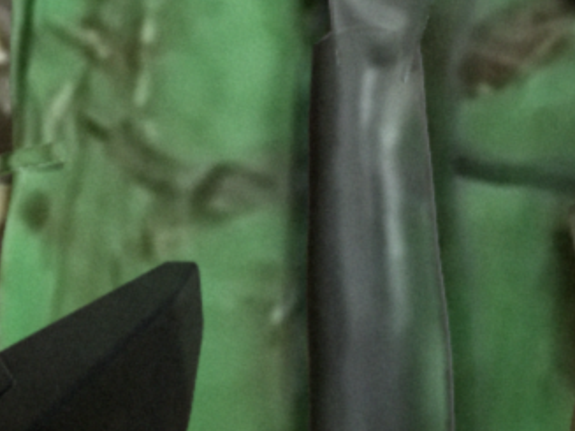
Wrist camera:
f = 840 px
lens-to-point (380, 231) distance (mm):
168
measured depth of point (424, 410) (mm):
165
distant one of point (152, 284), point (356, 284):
point (356, 284)
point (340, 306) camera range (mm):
168
